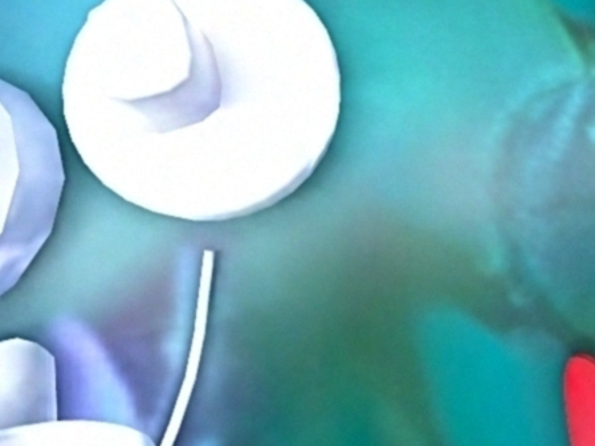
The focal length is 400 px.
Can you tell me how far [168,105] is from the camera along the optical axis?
0.405 feet

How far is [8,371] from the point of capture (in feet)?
0.528

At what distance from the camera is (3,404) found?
0.155m

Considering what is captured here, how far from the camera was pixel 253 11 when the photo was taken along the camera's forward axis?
0.141m

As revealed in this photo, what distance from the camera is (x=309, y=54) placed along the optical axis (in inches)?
5.72

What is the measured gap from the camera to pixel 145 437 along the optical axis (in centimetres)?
15.6

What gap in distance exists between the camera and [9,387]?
0.158 metres
